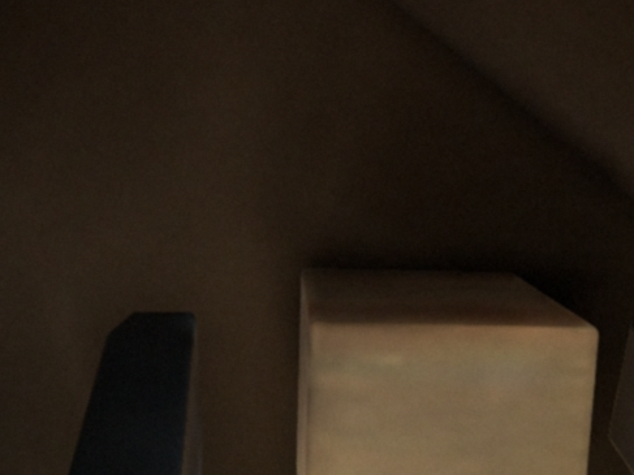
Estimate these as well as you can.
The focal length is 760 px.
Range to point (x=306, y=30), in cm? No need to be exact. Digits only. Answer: 10
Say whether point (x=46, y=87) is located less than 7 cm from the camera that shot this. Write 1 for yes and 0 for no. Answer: 0
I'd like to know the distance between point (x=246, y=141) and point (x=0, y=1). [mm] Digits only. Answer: 38
